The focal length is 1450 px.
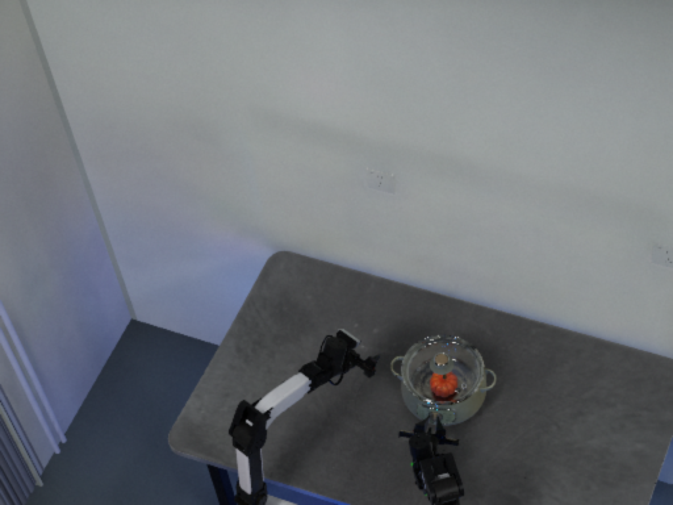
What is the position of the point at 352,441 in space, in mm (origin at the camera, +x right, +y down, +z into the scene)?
(48, 549, 4221)

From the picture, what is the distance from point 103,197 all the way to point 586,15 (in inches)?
81.16

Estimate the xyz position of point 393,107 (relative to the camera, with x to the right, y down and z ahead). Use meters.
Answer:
(0.154, -0.390, 3.893)

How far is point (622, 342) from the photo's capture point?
4337mm

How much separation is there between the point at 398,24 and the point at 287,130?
2.130 ft

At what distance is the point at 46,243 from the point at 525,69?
1.852 m

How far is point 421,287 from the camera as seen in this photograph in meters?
4.530

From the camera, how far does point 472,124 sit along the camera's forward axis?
150.45 inches

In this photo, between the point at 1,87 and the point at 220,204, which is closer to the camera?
the point at 1,87

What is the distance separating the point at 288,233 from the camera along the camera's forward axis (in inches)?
180.53

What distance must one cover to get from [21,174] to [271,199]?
0.769 m

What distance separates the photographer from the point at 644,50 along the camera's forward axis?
11.072 feet

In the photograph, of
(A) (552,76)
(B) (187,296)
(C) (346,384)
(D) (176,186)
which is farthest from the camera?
(B) (187,296)

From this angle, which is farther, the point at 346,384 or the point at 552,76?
the point at 346,384

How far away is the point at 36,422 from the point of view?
496.6cm

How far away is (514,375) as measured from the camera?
4308mm

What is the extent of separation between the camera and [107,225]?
4.996m
